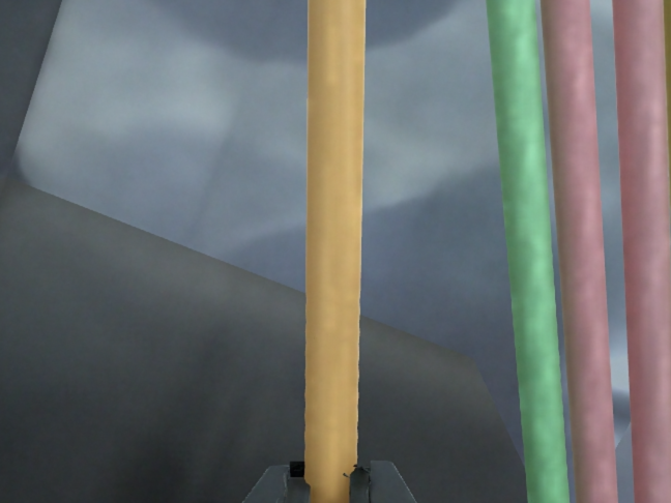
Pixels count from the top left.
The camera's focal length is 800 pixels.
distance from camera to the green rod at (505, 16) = 0.096 m
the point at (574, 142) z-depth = 0.099 m
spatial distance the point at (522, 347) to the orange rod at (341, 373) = 0.032 m
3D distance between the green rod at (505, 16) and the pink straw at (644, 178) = 0.027 m
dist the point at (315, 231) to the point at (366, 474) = 0.028 m
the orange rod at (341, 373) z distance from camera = 0.086 m
